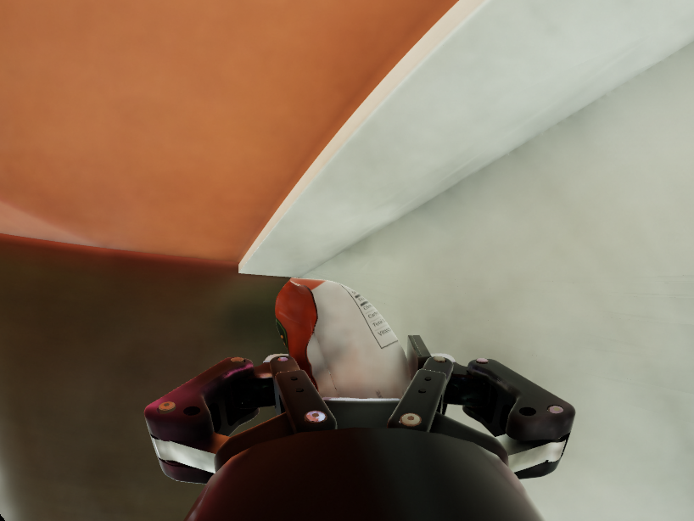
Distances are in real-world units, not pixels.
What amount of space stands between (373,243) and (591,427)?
26.5 centimetres

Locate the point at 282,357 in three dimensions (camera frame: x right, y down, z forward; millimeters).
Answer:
(-29, 44, 135)

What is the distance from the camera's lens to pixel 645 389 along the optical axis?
0.320ft

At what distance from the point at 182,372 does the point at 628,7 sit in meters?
0.562

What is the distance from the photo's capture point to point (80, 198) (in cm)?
23.0

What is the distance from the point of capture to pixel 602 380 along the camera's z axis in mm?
121

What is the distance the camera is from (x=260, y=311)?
0.477 m

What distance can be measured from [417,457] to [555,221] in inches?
6.78

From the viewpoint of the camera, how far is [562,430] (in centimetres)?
7.1

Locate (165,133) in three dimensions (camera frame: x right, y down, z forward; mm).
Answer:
(-121, -81, 170)

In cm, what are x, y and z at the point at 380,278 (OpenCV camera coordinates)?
(3.4, 1.9, 31.8)

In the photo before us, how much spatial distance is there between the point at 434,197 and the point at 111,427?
511 millimetres

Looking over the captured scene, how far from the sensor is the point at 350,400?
0.103m

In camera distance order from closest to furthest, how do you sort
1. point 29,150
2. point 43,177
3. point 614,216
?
point 614,216, point 29,150, point 43,177

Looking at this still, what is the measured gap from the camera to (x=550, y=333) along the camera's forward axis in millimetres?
156

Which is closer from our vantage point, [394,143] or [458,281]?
[394,143]

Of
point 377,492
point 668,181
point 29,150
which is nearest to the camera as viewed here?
point 377,492

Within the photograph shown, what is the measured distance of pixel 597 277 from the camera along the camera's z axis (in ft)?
0.432

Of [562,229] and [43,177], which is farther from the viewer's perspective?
[43,177]

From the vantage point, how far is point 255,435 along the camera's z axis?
0.079 metres

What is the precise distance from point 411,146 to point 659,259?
16.0 centimetres

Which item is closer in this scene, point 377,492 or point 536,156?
point 377,492

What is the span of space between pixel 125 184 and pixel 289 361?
22.1cm
